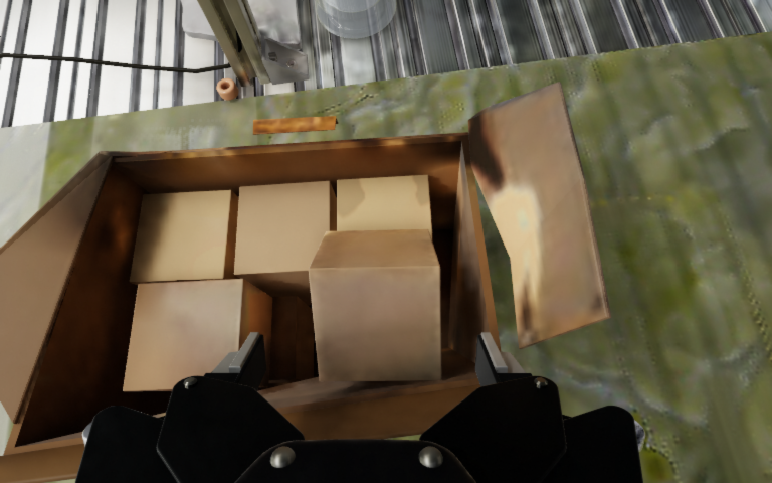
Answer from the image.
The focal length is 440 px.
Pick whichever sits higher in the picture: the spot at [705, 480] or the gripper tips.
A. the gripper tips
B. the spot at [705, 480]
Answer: A. the gripper tips
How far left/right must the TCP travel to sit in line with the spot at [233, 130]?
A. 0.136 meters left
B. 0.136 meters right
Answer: A. 0.136 meters left
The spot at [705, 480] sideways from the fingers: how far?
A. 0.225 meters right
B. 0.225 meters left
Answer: A. 0.225 meters right
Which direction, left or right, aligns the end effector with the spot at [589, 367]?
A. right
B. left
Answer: A. right
